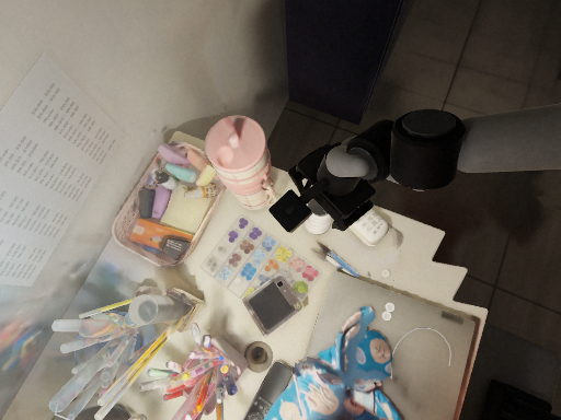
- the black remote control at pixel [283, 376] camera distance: 58.7 cm.
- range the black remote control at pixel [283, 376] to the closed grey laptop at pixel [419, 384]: 22.4 cm.
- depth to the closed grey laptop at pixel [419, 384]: 56.8 cm.
